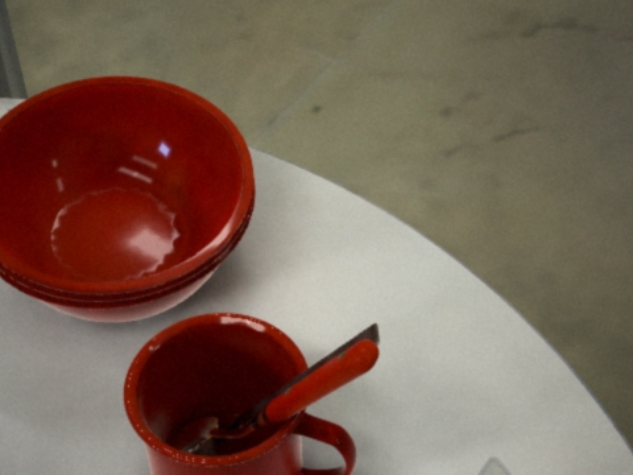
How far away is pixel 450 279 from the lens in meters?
0.848

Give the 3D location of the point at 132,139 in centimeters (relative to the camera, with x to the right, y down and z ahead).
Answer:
(-11.2, -6.0, 87.1)

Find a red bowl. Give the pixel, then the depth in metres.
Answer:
(176, 202), 0.863 metres

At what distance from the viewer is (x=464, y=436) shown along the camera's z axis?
77.4 centimetres

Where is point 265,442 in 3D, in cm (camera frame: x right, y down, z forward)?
(-2.4, 9.7, 67.9)

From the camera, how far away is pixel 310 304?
837 mm

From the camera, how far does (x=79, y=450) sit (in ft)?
2.535

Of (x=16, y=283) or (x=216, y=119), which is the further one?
(x=216, y=119)

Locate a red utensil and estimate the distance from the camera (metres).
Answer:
(339, 366), 0.634 metres

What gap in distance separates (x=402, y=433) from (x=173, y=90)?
247 millimetres

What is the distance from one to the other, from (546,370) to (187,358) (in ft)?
0.673

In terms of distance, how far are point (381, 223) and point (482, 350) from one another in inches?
4.39

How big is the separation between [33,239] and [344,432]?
24.0cm

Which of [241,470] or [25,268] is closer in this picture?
[241,470]

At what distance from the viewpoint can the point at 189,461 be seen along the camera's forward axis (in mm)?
672

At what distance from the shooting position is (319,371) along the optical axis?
0.652 meters

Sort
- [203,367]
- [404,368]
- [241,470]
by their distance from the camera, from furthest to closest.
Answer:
1. [404,368]
2. [203,367]
3. [241,470]

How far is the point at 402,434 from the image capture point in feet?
2.545

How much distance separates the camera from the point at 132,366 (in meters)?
0.709
